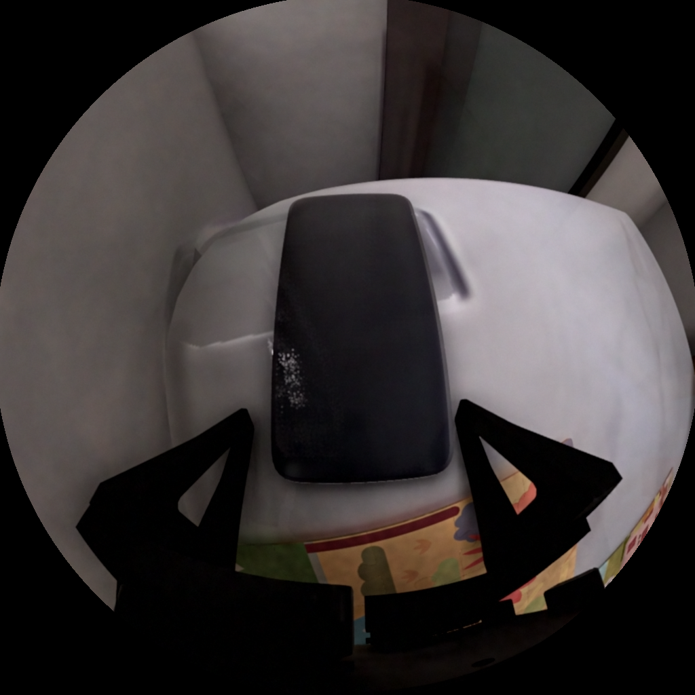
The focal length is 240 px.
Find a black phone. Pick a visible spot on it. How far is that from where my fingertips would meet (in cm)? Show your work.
Where the fingertips would meet: pixel (354, 417), depth ≈ 10.7 cm
Black phone: pixel (328, 408), depth ≈ 10.4 cm
Ahead = object depth - fingertip depth = 10.4 - 10.7 = -0.3 cm
Right of the fingertips ≈ -1.1 cm
Down from the fingertips ≈ -0.5 cm
Straight-line distance = sqrt(ahead^2 + right^2 + down^2) = sqrt((-0.3)^2 + (-1.1)^2 + (-0.5)^2) = 1.2 cm
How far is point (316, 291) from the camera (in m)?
0.121
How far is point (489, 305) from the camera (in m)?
0.129
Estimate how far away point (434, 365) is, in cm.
10.8
